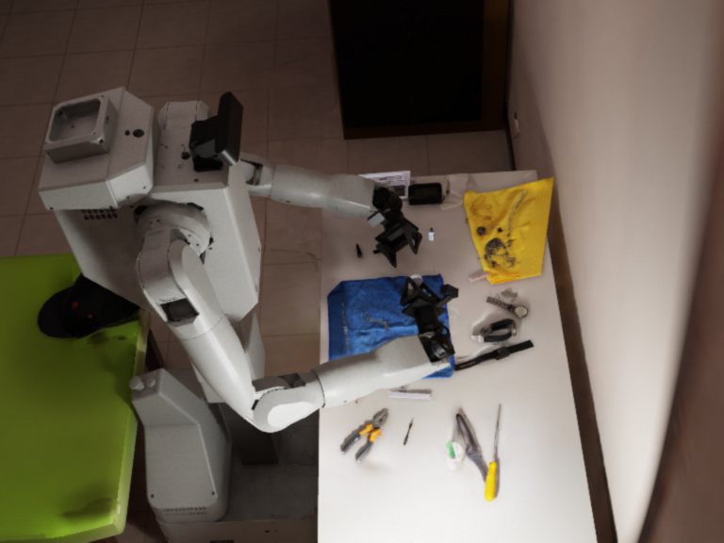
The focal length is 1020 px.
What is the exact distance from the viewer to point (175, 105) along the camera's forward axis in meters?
2.357

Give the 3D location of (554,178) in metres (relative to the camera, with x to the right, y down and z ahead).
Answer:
(0.575, -0.277, 3.032)

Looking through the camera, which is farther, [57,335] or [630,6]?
[57,335]

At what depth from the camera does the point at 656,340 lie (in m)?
1.869

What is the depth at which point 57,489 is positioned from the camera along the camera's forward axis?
2.788m

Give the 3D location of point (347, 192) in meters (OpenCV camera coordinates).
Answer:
(-0.040, -0.213, 2.758)

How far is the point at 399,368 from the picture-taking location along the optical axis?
7.868ft

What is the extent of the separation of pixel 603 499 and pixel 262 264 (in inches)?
72.99

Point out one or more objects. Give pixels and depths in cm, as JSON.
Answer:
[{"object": "orange black combination pliers", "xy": [378, 425], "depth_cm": 251.9}, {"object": "black rectangular box", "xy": [427, 189], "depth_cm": 296.5}, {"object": "yellow cloth", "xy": [527, 213], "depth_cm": 291.0}, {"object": "clear plastic bag", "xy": [452, 191], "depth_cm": 298.6}]

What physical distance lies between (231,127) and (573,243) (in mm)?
1100

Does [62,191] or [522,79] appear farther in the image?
[522,79]

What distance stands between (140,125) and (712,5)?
1.179m

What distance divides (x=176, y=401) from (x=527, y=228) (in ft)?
3.653

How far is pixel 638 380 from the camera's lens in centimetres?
203.8

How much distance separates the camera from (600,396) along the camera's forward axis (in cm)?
246.8

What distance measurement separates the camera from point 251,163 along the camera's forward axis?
2813 mm

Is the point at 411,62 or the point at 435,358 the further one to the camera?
the point at 411,62

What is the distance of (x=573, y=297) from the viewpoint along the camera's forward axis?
9.193 feet
